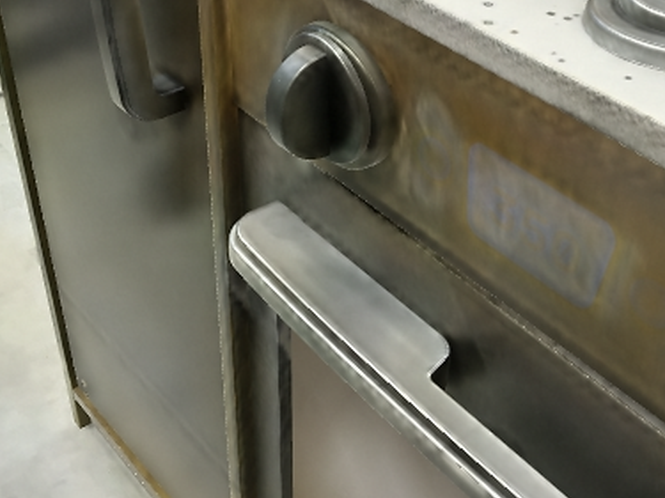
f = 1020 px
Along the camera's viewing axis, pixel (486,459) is 34 cm out.
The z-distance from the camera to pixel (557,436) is 35 cm.
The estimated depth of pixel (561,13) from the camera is 31 cm.
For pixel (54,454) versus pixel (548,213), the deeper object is pixel (54,454).
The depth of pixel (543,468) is 37 cm.
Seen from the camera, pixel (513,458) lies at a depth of 34 cm.
